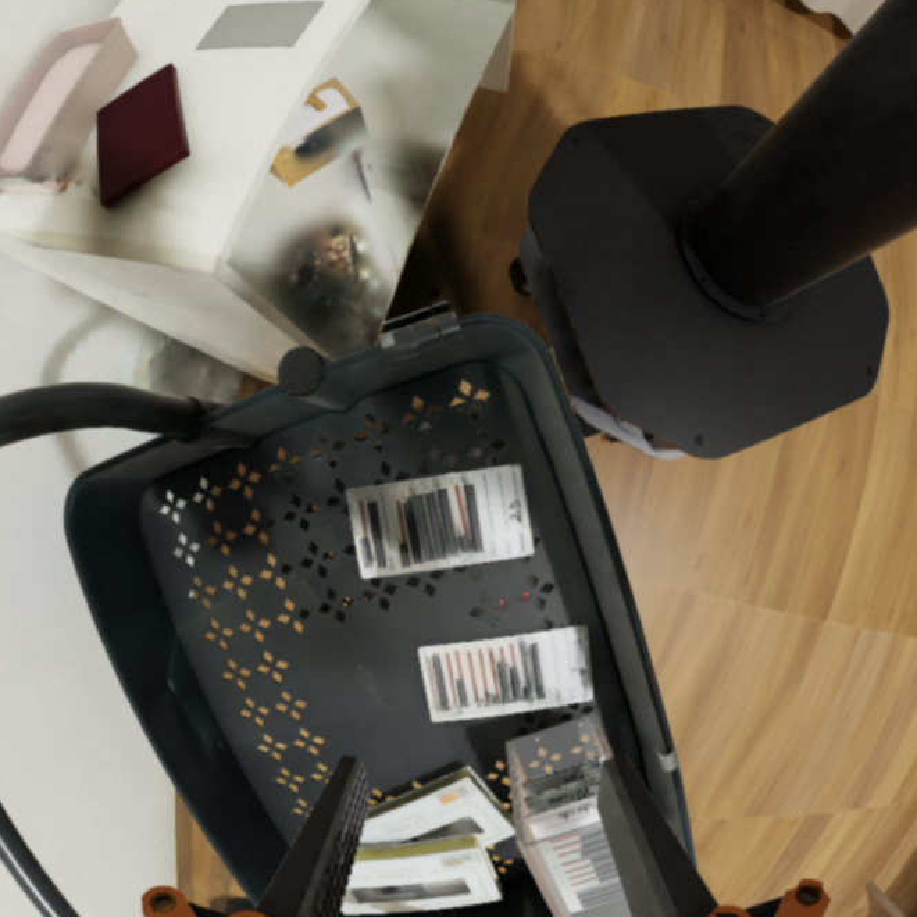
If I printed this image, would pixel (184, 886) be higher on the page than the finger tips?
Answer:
no
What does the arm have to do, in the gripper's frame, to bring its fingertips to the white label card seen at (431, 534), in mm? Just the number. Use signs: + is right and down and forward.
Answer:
[-27, -53, +131]
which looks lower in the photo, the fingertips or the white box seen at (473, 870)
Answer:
the white box seen at (473, 870)
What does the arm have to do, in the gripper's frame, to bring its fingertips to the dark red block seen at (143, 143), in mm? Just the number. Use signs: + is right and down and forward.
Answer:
[-227, -306, +109]
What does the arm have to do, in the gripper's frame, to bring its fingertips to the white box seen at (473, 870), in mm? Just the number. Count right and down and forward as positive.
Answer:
[-5, +171, +97]
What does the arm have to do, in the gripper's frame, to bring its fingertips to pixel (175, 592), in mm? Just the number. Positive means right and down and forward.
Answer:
[-196, -7, +133]
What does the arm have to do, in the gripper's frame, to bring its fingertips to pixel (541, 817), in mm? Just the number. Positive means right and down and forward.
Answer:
[+31, +89, +66]
